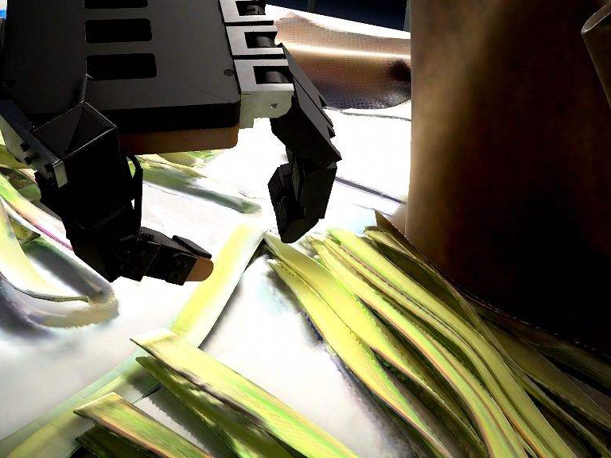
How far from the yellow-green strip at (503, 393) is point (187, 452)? It's about 216 mm.
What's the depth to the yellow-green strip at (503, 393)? The depth is 457 mm.
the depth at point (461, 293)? The camera is 578 mm from point (461, 293).
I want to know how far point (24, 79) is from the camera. About 326 mm from the camera.
